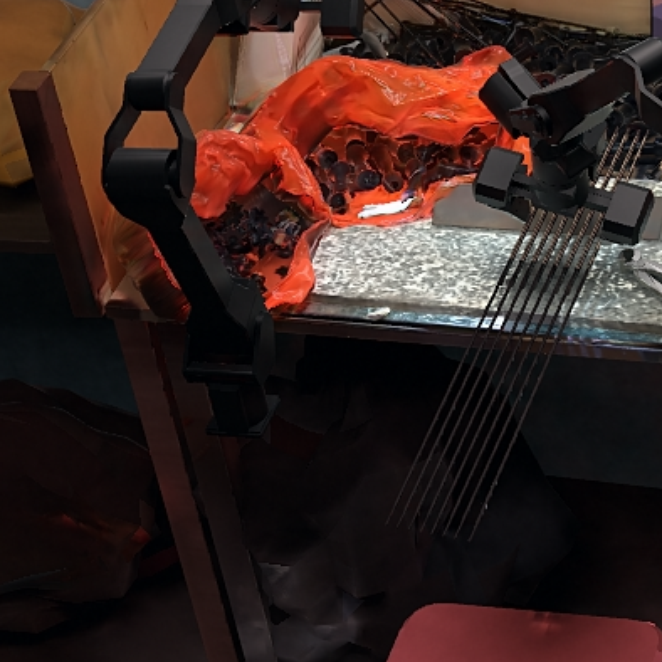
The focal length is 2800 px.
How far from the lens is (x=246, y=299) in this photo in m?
2.854

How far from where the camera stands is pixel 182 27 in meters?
2.732

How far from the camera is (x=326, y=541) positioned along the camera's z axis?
3.438 meters

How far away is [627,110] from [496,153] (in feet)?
1.052

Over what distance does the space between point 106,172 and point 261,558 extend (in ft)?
2.926

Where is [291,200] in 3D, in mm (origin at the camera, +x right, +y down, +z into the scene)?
(-45, -149, 3203)

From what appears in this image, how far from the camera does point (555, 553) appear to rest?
3544 millimetres

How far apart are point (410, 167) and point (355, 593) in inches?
21.69

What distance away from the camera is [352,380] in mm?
3403

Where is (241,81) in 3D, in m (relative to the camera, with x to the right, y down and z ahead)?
(-0.110, -0.306, 3.439)

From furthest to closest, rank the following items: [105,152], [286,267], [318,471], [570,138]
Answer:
1. [318,471]
2. [286,267]
3. [570,138]
4. [105,152]

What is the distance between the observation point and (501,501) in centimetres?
353.4

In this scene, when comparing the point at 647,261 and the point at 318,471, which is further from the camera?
the point at 318,471

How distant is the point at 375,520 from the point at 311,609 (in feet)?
0.586

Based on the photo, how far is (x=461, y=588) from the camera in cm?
346.5

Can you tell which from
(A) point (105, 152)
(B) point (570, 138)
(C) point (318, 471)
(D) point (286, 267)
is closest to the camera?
(A) point (105, 152)

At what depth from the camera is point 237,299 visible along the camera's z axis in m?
2.846

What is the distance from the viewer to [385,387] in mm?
3391

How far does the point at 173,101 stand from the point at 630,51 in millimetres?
435

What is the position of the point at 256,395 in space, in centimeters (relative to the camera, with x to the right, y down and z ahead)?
(-7.7, 6.7, 289.9)

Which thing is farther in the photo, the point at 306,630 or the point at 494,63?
the point at 306,630

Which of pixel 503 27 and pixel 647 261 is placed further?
pixel 503 27

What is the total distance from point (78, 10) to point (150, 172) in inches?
38.25
